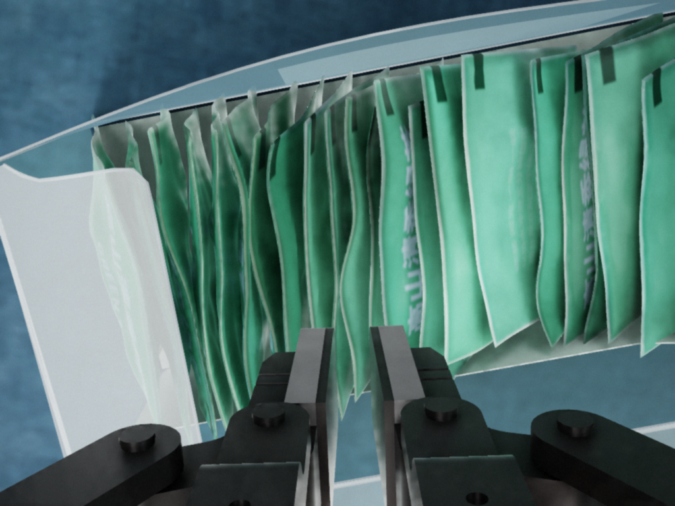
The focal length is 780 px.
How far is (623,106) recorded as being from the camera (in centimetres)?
22.3

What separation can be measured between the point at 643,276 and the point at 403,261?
70 mm

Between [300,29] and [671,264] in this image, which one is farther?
[300,29]

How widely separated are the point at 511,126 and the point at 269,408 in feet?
0.445

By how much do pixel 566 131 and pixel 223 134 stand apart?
10.3 centimetres

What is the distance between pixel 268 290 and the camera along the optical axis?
203 millimetres

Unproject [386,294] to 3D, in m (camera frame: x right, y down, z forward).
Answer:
(0.014, 0.012, 0.215)

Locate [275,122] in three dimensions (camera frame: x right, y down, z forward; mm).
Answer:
(-18, -38, 224)

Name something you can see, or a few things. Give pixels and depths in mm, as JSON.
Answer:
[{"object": "green sachet", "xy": [167, 153], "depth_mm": 205}]

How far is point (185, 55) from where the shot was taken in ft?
0.866

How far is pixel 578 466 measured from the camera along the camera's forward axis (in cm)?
10.2

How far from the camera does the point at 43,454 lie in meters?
0.302

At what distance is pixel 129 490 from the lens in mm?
101

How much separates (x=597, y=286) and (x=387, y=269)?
2.69 inches

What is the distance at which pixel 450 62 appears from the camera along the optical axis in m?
0.263

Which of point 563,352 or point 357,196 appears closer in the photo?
point 357,196

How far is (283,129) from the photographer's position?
0.231 m

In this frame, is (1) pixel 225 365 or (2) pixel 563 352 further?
(2) pixel 563 352
